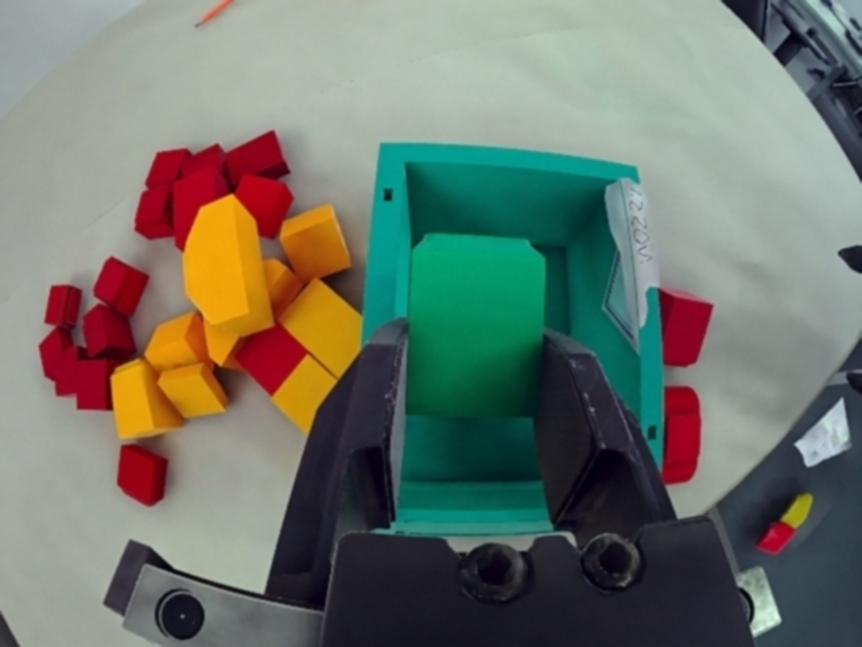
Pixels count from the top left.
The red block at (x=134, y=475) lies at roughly 18.5cm from the camera.
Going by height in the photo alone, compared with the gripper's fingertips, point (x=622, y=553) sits lower.
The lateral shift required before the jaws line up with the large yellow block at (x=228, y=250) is 10.6cm left.
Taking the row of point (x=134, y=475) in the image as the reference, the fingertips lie above it.
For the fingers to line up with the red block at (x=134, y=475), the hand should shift 19.9cm left.
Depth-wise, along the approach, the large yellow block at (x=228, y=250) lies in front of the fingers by 6.4cm.
